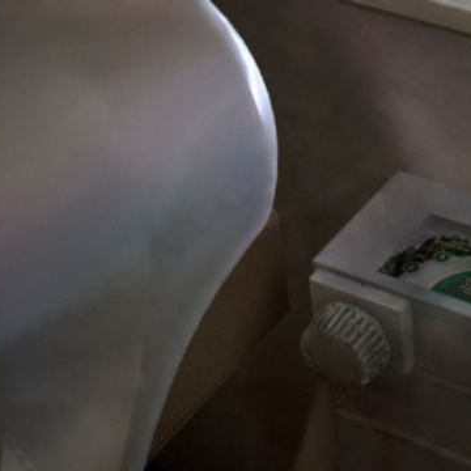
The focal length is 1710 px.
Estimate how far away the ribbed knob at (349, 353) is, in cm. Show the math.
True size: about 5.9 cm
Edges: (314, 318), (373, 377)
Apparent size = sqrt((373 - 314)^2 + (377 - 318)^2) = 83 px
Distance from the camera = focal length * true size / apparent size = 1710 * 5.9 / 83 = 121.6 cm
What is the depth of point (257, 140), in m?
0.461
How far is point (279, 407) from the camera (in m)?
1.588
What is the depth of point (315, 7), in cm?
126.8
